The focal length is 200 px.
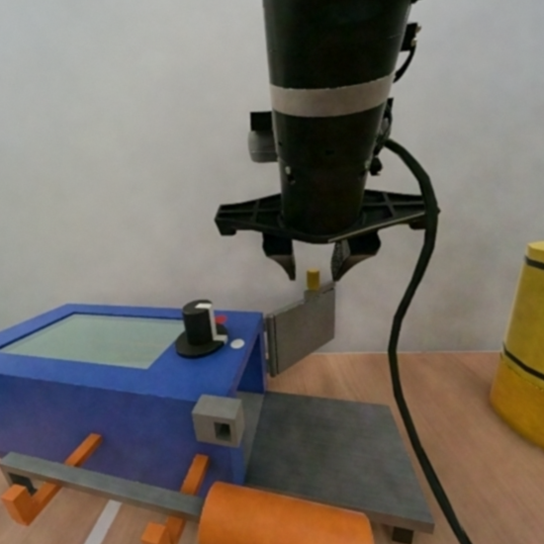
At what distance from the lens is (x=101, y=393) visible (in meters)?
0.132

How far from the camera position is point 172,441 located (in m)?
0.134

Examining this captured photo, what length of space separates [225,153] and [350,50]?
0.205 m

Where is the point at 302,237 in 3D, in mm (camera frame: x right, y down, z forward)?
(20, -27, 139)

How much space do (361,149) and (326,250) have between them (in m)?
0.181

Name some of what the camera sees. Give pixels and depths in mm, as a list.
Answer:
- hook (247, 526): 97 mm
- yellow cylinder (538, 408): 194 mm

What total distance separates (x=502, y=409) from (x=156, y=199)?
1.486 ft

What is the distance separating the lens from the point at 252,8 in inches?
7.26

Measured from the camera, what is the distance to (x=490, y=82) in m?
0.200

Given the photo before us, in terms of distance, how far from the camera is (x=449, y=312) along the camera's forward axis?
0.967 ft

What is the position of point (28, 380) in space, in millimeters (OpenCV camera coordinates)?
(-164, 69, 142)

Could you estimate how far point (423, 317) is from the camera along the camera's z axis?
0.980 feet

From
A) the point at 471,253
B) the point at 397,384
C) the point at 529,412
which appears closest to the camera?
the point at 397,384

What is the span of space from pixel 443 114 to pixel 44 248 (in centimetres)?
54.7

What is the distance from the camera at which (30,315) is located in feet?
1.063

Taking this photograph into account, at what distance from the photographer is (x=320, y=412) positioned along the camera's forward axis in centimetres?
19.7

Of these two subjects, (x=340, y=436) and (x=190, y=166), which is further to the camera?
(x=190, y=166)
